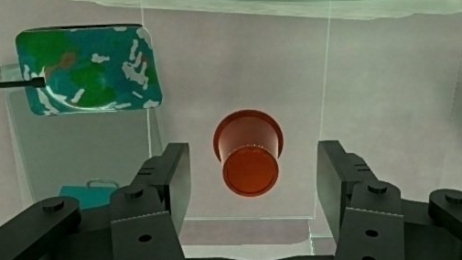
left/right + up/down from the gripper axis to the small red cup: That's 0.7 centimeters to the left and 0.6 centimeters up.
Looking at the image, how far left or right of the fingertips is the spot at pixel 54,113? Just about 7.7 centimeters to the left.
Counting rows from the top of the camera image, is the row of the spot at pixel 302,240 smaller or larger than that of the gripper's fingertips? The row number is larger for the spot at pixel 302,240.
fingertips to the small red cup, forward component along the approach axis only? Around 1.5 centimeters forward.
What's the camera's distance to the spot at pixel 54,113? Approximately 16.4 centimeters.
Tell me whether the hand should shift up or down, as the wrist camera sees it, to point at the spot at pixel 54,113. Up, in the camera frame.
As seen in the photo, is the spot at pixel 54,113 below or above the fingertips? The spot at pixel 54,113 appears above the fingertips in the photo.
